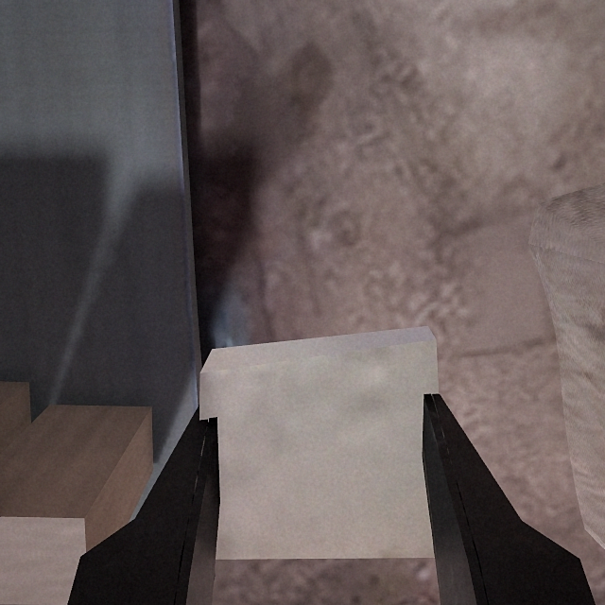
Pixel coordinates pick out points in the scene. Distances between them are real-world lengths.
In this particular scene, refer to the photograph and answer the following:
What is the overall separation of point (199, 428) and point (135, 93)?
16.2 centimetres

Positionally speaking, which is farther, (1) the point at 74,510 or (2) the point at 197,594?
(1) the point at 74,510

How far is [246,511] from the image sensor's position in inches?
4.18

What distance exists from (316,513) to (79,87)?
175 millimetres

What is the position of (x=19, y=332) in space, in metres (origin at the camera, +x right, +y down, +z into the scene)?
(-0.098, 0.010, 0.247)

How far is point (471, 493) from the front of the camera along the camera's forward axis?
0.089 metres

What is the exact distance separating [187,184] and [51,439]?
3.68 inches

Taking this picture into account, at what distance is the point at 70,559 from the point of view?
6.95 inches

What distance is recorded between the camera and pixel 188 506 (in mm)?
86

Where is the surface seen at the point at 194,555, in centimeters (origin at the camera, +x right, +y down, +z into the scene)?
(-1.2, 2.8, 8.1)

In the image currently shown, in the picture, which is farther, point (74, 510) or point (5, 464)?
point (5, 464)

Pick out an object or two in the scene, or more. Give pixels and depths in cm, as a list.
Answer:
- small cream square slab (290,466): 10.6 cm

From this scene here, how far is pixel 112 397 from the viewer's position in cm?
25.2

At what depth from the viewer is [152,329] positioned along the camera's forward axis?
247mm

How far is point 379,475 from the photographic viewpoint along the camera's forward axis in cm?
10.9

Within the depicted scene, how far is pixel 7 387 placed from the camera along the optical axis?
242mm

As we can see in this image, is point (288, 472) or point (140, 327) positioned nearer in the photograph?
point (288, 472)

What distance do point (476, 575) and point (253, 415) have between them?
0.039 m
